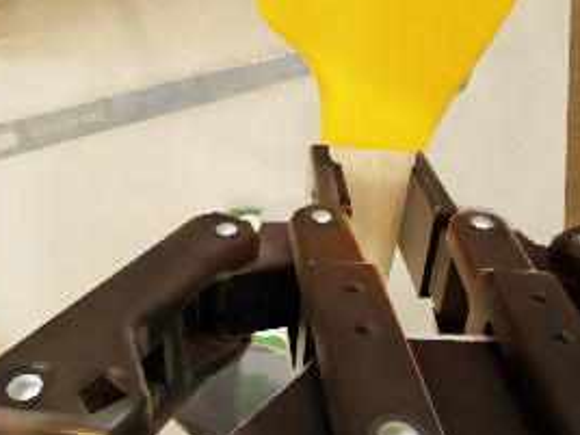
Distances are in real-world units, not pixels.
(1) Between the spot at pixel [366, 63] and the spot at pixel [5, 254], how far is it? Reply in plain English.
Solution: They're about 34.1 centimetres apart.
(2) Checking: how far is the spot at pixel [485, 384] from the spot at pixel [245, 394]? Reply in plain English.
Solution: Looks like 24.1 centimetres.
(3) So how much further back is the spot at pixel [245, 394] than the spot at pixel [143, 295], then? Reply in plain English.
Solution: The gap is 22.1 centimetres.
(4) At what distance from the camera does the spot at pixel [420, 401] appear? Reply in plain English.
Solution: Estimated at 7.9 centimetres.
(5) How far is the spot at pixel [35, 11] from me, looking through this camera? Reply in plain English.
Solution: I'd estimate 31.7 centimetres.
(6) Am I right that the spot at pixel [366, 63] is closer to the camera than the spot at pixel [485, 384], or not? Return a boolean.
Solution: false
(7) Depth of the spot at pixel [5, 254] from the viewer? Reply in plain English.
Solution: It's 40.8 centimetres away.
